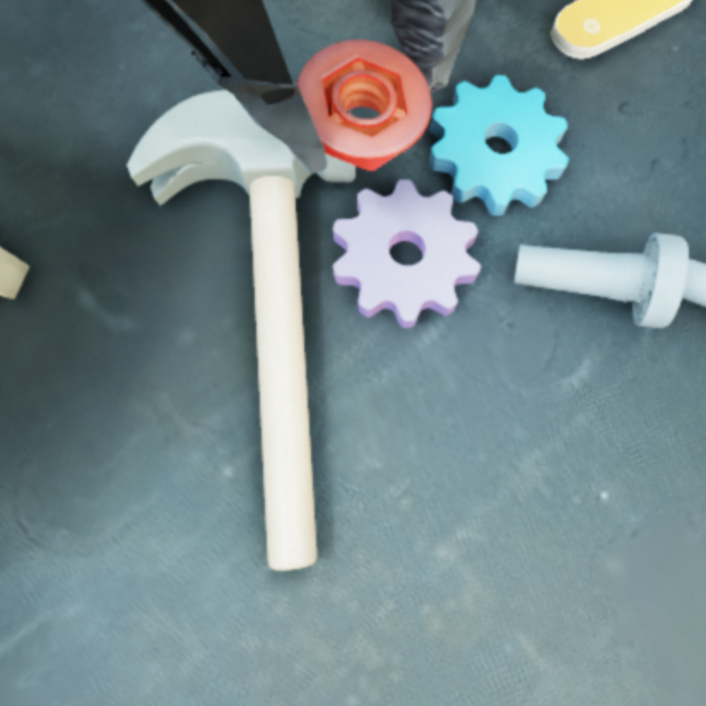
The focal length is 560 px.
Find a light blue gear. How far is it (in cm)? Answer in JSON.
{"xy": [458, 122], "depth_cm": 21.3}
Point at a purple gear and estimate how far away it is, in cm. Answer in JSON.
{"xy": [433, 288], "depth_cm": 19.9}
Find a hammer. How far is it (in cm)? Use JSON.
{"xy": [176, 144], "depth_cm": 18.1}
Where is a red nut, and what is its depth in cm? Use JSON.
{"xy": [385, 81], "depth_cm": 14.7}
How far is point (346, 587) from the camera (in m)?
0.186
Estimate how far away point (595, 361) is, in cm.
21.1
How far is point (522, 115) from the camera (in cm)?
21.6
